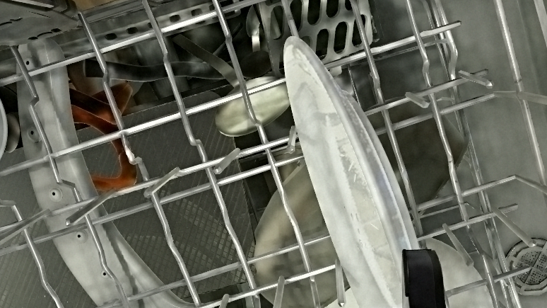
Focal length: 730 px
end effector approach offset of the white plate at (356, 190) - 22.5 cm
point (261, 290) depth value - 49.8 cm
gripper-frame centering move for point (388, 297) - left by 3.0 cm; down by 11.0 cm
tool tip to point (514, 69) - 27.9 cm
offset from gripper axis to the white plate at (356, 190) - left by 4.8 cm; down by 4.6 cm
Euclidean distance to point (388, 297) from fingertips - 25.2 cm
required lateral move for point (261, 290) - left
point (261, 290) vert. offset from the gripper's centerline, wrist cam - down by 13.9 cm
